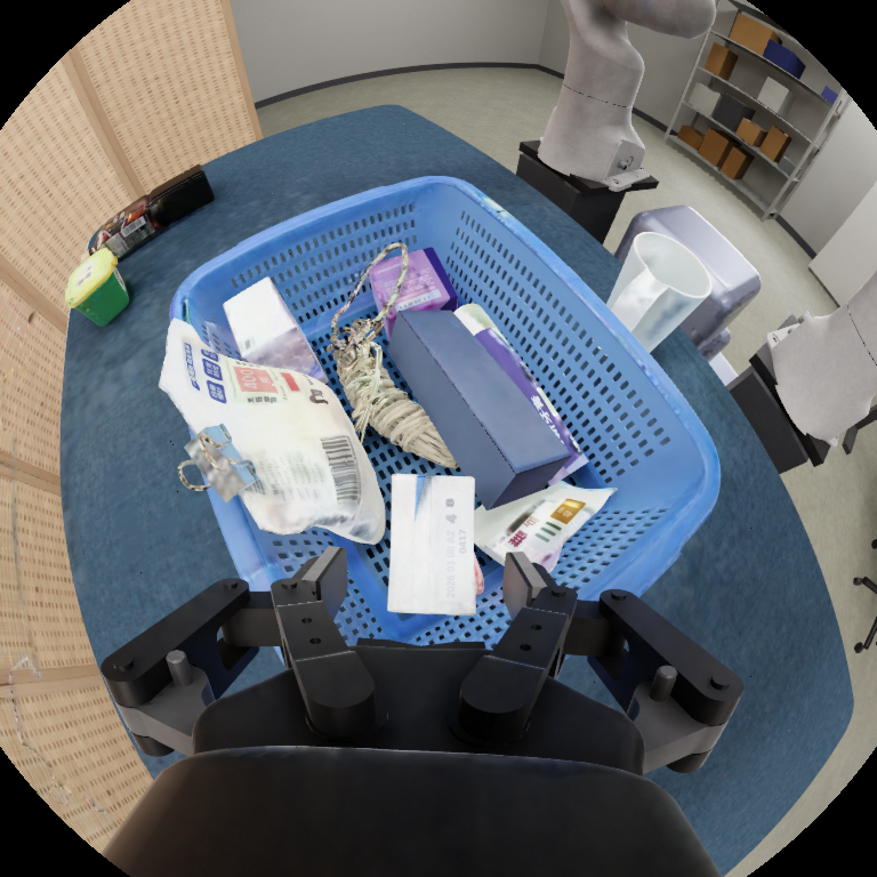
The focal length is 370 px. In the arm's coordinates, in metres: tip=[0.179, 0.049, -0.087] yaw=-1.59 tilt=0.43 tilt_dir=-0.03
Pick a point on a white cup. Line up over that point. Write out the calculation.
White cup: at (651, 266)
Going straight down, the gripper lands at: (425, 573)
Gap right in the image: about 0.205 m
Gap up in the image: about 0.262 m
Image right, in the arm's axes = (cos(yaw), sin(yaw)) = (cos(-1.59), sin(-1.59)) = (-0.019, -1.000)
Image up, in the arm's axes = (-sin(yaw), cos(yaw)) = (1.000, -0.019)
Move = gap right * image right + gap up * image up = 0.205 * (-0.019, -1.000) + 0.262 * (1.000, -0.019) = (0.258, -0.210) m
Goal = tip + move = (0.179, 0.049) + (0.258, -0.210) = (0.437, -0.161) m
Length of the move = sqrt(0.258^2 + (-0.210)^2) = 0.333 m
Lined up already (within 0.02 m)? 0.333 >= 0.02, so no
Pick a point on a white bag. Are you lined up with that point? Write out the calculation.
White bag: at (295, 466)
Going straight down, the gripper lands at: (425, 573)
Gap right in the image: about -0.067 m
Gap up in the image: about 0.048 m
Image right, in the arm's axes = (cos(yaw), sin(yaw)) = (cos(-1.59), sin(-1.59)) = (-0.019, -1.000)
Image up, in the arm's axes = (-sin(yaw), cos(yaw)) = (1.000, -0.019)
Move = gap right * image right + gap up * image up = -0.067 * (-0.019, -1.000) + 0.048 * (1.000, -0.019) = (0.049, 0.066) m
Goal = tip + move = (0.179, 0.049) + (0.049, 0.066) = (0.228, 0.115) m
Length of the move = sqrt(0.049^2 + 0.066^2) = 0.082 m
Lined up (within 0.02 m)? 0.082 >= 0.02, so no
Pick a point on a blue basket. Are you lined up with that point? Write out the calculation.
Blue basket: at (682, 485)
Going straight down, the gripper lands at: (425, 573)
Gap right in the image: about 0.159 m
Gap up in the image: about 0.046 m
Image right, in the arm's axes = (cos(yaw), sin(yaw)) = (cos(-1.59), sin(-1.59)) = (-0.019, -1.000)
Image up, in the arm's axes = (-sin(yaw), cos(yaw)) = (1.000, -0.019)
Move = gap right * image right + gap up * image up = 0.159 * (-0.019, -1.000) + 0.046 * (1.000, -0.019) = (0.043, -0.160) m
Goal = tip + move = (0.179, 0.049) + (0.043, -0.160) = (0.222, -0.111) m
Length of the move = sqrt(0.043^2 + (-0.160)^2) = 0.166 m
Lined up (within 0.02 m)? 0.166 >= 0.02, so no
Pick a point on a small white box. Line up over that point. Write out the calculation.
Small white box: at (443, 563)
Going straight down, the gripper lands at: (425, 573)
Gap right in the image: about 0.008 m
Gap up in the image: about 0.004 m
Image right, in the arm's axes = (cos(yaw), sin(yaw)) = (cos(-1.59), sin(-1.59)) = (-0.019, -1.000)
Image up, in the arm's axes = (-sin(yaw), cos(yaw)) = (1.000, -0.019)
Move = gap right * image right + gap up * image up = 0.008 * (-0.019, -1.000) + 0.004 * (1.000, -0.019) = (0.004, -0.008) m
Goal = tip + move = (0.179, 0.049) + (0.004, -0.008) = (0.183, 0.041) m
Length of the move = sqrt(0.004^2 + (-0.008)^2) = 0.009 m
Lined up already (within 0.02 m)? 0.009 < 0.02, so yes
